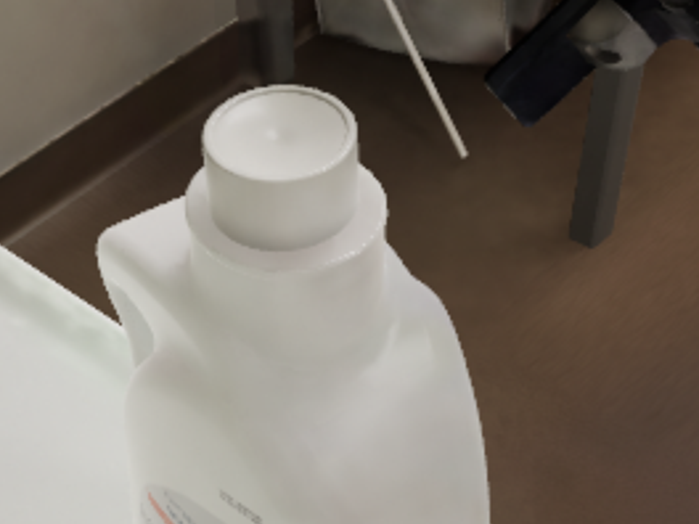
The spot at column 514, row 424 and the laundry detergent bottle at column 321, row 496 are 181 cm apart.
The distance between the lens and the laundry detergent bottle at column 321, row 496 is 47 cm.
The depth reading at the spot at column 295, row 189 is 44 cm.
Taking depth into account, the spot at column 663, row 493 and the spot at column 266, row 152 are 181 cm apart.
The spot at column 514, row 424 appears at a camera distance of 225 cm.
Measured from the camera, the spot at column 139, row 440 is 54 cm away.
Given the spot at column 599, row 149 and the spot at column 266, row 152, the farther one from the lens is the spot at column 599, row 149.
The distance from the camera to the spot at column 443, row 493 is 49 cm.
